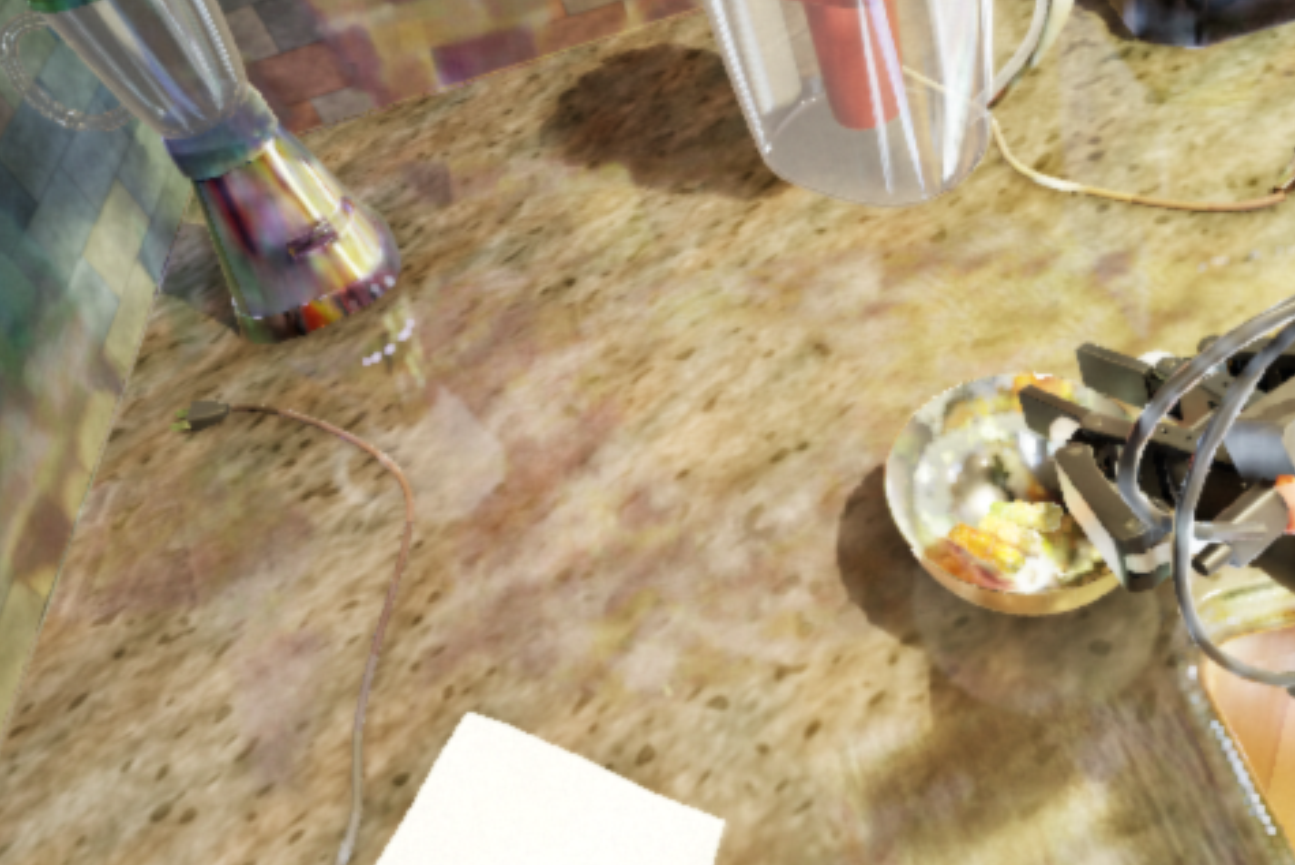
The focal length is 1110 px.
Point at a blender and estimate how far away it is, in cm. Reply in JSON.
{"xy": [328, 249], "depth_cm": 80.9}
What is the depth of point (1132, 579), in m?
0.391
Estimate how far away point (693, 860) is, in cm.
48.3
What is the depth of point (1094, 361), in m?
0.483
